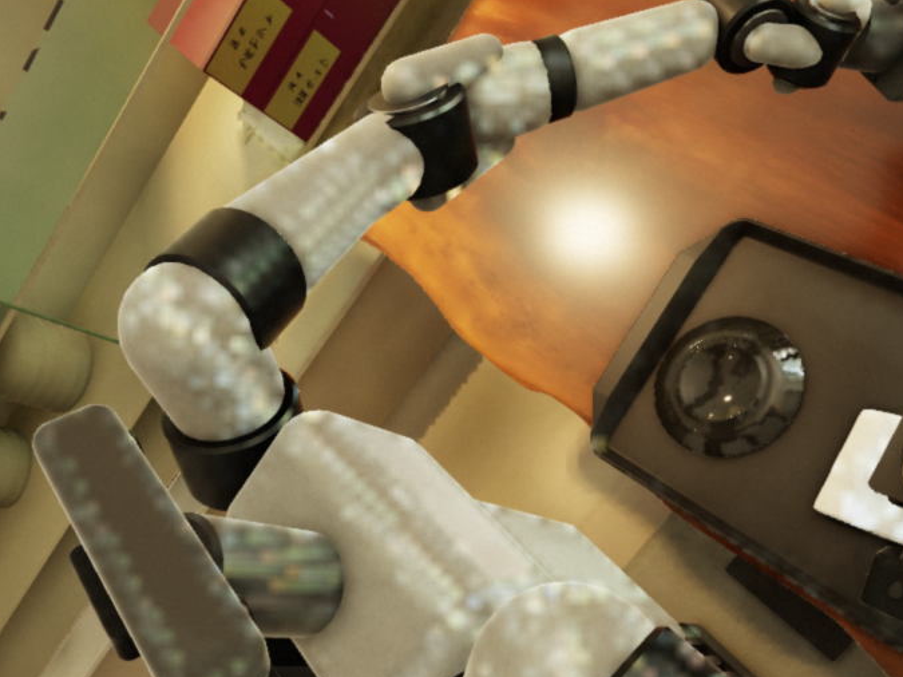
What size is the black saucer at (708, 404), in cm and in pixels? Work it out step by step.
Actual span: about 15.1 cm
Edge pixels: (654, 385), (803, 385)
Span in pixels = 803 - 654 = 149 px
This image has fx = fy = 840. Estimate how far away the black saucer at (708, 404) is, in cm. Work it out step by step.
Depth = focal length * actual span / span in pixels = 840 * 15.1 / 149 = 85.1 cm
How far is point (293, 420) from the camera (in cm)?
51.5
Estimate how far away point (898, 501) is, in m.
0.618
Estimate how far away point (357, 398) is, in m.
1.965
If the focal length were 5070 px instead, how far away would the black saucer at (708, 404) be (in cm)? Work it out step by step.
Depth = focal length * actual span / span in pixels = 5070 * 15.1 / 149 = 513.8 cm
